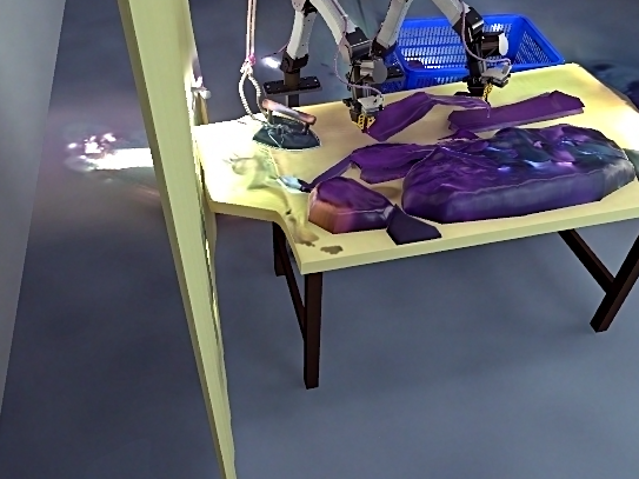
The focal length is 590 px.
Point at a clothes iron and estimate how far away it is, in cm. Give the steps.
Location: (299, 134)
Endpoints: (256, 119), (320, 140)
Span in the image = √((320 - 256)² + (140 - 119)²) = 67 px
True span ≈ 22.1 cm
Depth = focal length × true span / span in the image = 590 × 22.1 / 67 = 194.6 cm
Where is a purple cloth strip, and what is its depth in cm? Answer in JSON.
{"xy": [417, 108], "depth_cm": 182.0}
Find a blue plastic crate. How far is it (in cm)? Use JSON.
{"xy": [398, 58], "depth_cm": 231.6}
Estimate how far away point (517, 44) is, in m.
2.601
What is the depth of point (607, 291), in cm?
214.5
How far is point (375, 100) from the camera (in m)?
1.740
